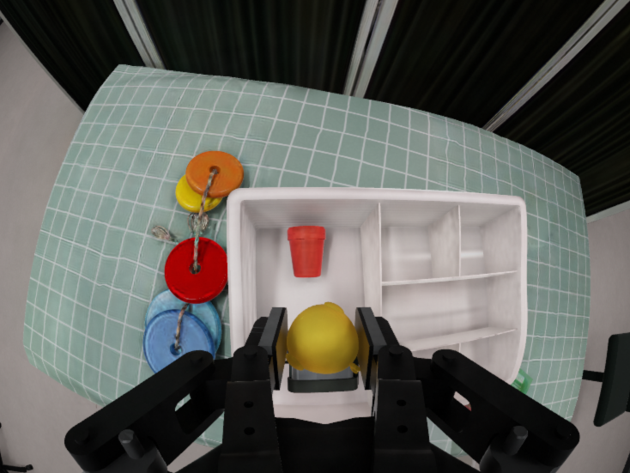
**Between the orange disc at [198, 183] and the small red cup at [304, 247], what's the distance?**
0.251 metres

**depth of the spot at pixel [234, 448]**
0.046 metres

**Between the orange disc at [198, 183] and the small red cup at [304, 247], which is nearer the lens?**
The small red cup

**Which is nearer to the camera, would you say: the spot at pixel [606, 108] or the spot at pixel [366, 256]?**
The spot at pixel [366, 256]

